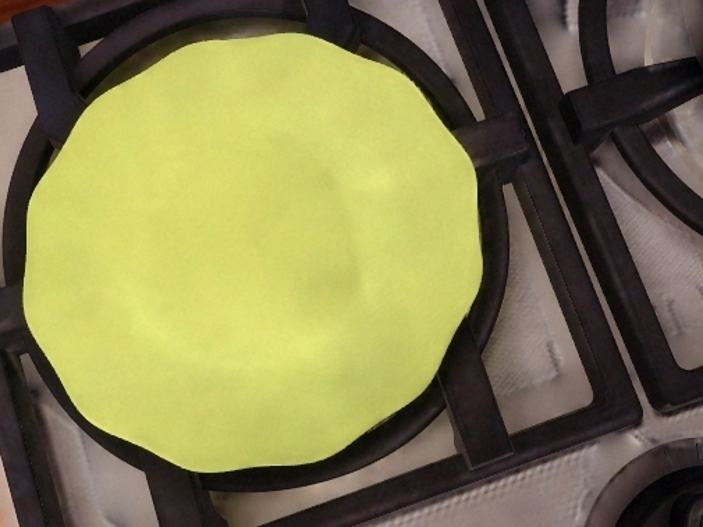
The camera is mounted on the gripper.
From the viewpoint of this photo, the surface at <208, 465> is 206 millimetres away.
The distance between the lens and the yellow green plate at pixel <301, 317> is 219 millimetres.
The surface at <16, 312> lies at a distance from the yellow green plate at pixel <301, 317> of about 61 millimetres.
